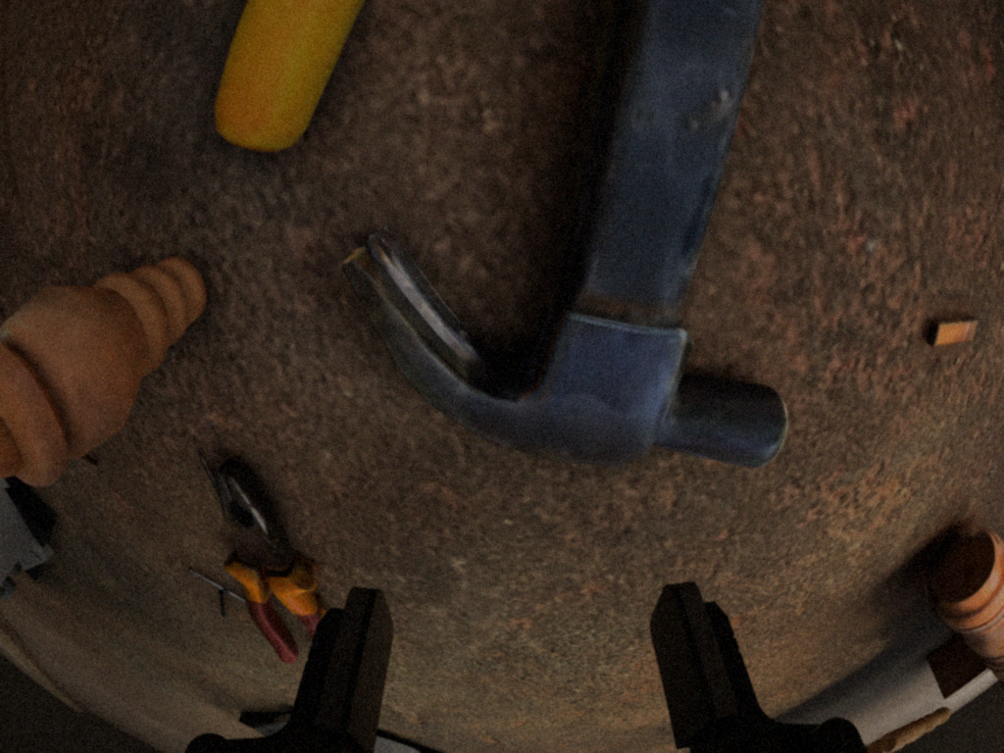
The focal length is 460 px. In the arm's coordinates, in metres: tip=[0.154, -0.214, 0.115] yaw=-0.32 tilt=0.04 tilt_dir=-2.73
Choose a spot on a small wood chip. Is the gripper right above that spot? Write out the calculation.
Small wood chip: pixel (958, 333)
Where the gripper would land: (523, 448)
Error right in the image ≈ 0.179 m
Error up in the image ≈ 0.054 m
Image right, in the arm's axes = (cos(yaw), sin(yaw)) = (cos(-0.32), sin(-0.32)) = (0.949, -0.315)
Image up, in the arm's axes = (-sin(yaw), cos(yaw)) = (0.315, 0.949)
Move = error right × image right + error up × image up = 0.179 × (0.949, -0.315) + 0.054 × (0.315, 0.949) = (0.187, -0.005) m
Target = tip + move = (0.154, -0.214) + (0.187, -0.005) = (0.341, -0.219) m
Length of the move = √(0.187² + (-0.005)²) = 0.187 m
Lined up (within 0.02 m)? 0.187 ≥ 0.02, so no
